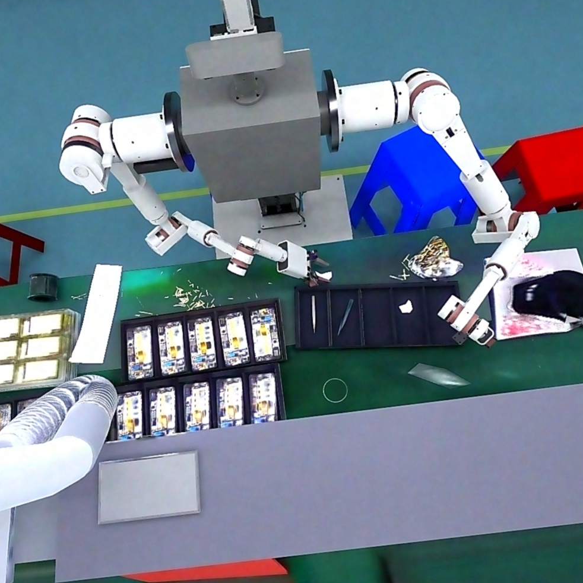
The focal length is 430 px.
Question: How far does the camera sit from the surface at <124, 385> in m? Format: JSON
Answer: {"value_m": 1.25}

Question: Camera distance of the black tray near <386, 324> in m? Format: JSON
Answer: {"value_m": 1.26}

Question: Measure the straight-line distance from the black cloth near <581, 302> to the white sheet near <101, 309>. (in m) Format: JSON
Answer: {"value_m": 1.44}

